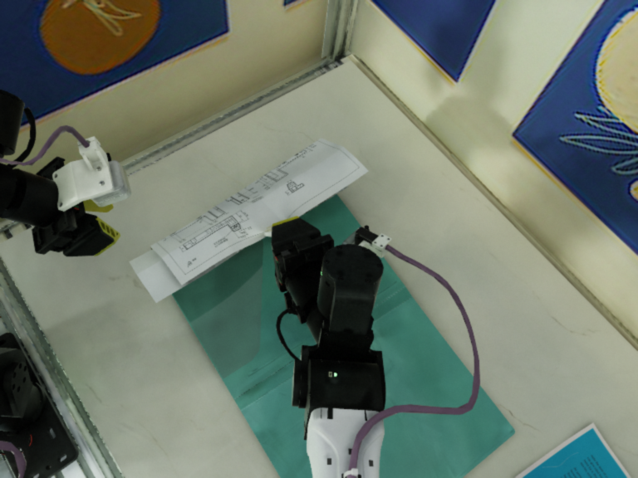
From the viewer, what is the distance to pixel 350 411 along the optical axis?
17.64 inches

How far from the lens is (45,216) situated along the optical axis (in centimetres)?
58.8

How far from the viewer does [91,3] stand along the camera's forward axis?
2.171 ft

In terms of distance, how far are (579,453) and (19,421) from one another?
74.5 centimetres

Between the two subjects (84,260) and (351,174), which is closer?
(351,174)

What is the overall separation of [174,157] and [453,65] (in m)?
0.488

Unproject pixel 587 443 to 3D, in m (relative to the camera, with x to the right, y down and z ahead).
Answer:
(0.383, 0.292, 0.740)

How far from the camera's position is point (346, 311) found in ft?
1.532

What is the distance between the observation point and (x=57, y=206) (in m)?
0.592

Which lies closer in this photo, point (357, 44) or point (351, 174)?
point (351, 174)

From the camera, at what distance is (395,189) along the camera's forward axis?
90.3 cm

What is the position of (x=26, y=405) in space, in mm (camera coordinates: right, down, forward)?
(-356, 203, 634)

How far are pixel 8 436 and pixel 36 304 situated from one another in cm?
18.6

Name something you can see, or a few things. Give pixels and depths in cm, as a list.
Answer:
- white printed paper sheet (301,181): 71.3 cm

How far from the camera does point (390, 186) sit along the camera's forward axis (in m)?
0.905

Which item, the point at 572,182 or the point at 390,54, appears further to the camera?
the point at 390,54

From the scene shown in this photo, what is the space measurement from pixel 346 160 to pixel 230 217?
0.185 metres

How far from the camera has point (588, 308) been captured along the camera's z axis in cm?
83.7
